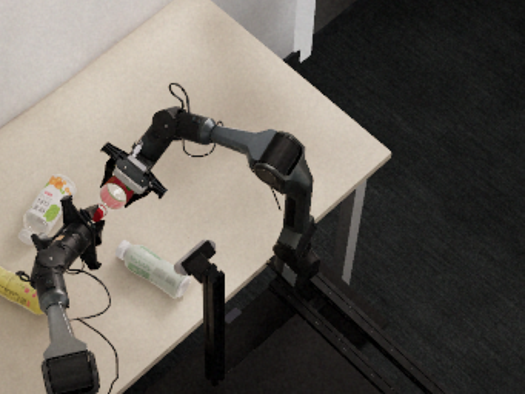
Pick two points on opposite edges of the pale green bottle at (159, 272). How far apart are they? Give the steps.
Real size ≈ 16.7 cm
Opposite edges: (123, 248), (186, 290)
Apparent size = √((186 - 123)² + (290 - 248)²) = 76 px
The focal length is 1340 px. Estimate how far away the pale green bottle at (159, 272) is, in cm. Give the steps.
Distance = focal length · real size / apparent size = 1340 · 16.7 / 76 = 294.4 cm
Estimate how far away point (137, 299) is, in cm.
294.0
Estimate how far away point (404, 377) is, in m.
3.589
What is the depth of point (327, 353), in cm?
285.7
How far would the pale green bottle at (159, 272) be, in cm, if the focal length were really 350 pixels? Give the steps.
Distance = focal length · real size / apparent size = 350 · 16.7 / 76 = 76.9 cm
